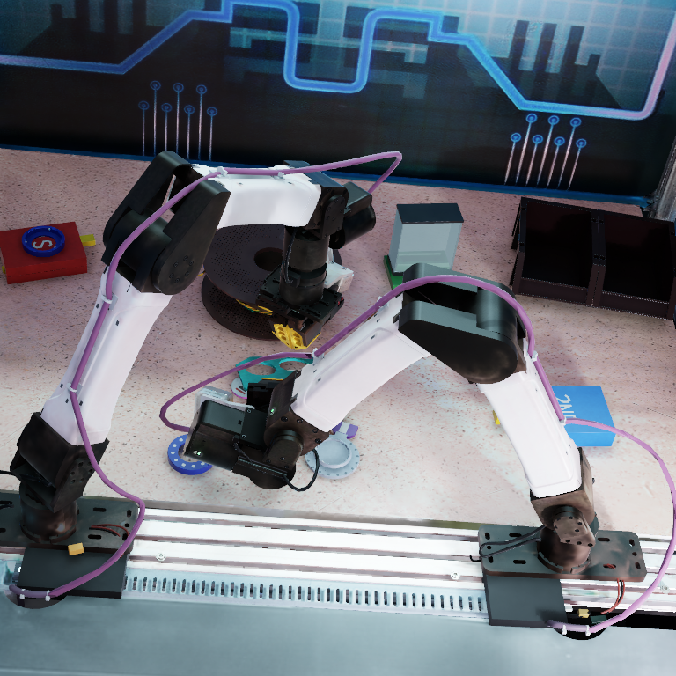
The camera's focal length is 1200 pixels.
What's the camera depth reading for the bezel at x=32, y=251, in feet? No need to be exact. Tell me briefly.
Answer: About 6 ft from the camera.
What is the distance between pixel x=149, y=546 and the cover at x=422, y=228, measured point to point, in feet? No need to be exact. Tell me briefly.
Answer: Best guess: 2 ft.
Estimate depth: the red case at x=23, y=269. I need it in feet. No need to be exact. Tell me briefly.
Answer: About 6 ft.
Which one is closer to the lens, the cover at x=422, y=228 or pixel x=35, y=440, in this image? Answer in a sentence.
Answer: Pixel x=35, y=440 is the nearer one.
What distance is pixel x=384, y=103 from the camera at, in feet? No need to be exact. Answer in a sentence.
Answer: It's roughly 6 ft from the lens.
